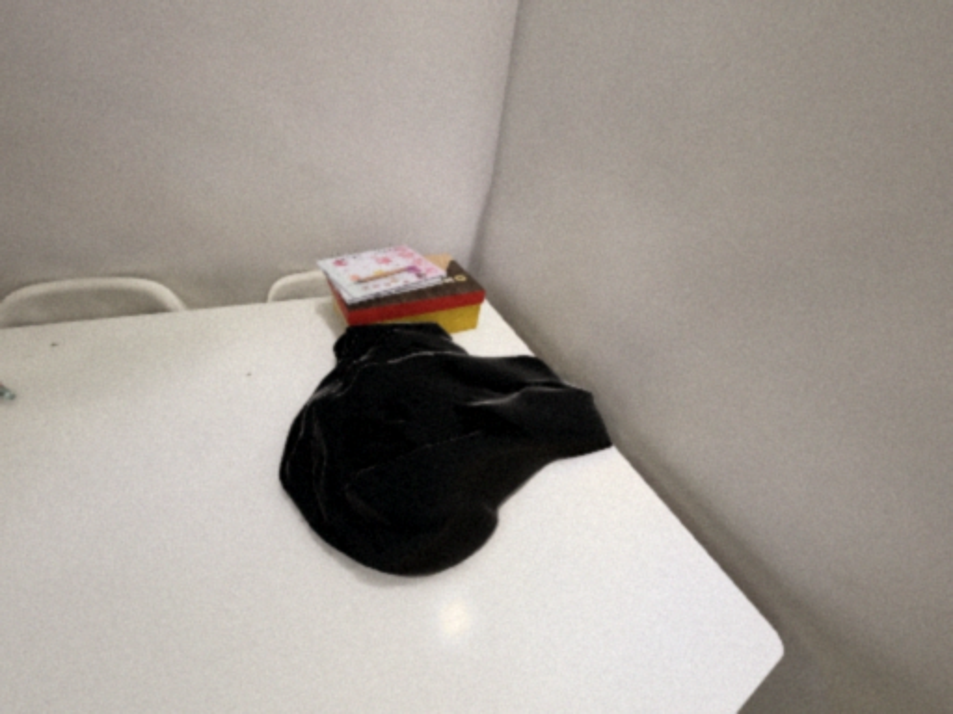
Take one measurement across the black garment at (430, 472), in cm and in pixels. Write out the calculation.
Actual size ~ 36.5 cm
Edge pixels: (378, 570), (493, 357)
Size in the image = sqrt((493 - 378)**2 + (570 - 357)**2) = 242 px
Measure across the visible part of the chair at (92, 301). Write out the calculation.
Actual size ~ 8.1 cm
Edge pixels: (90, 277), (94, 319)
Size in the image = sqrt((94 - 90)**2 + (319 - 277)**2) = 42 px
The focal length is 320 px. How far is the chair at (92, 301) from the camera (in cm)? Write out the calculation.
Distance = focal length * actual size / size in the image = 320 * 8.1 / 42 = 61.7 cm
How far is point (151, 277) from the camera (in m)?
0.67
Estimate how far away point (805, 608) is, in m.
0.40
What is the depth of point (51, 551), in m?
0.34
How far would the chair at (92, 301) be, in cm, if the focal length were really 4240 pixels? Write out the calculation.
Distance = focal length * actual size / size in the image = 4240 * 8.1 / 42 = 817.7 cm
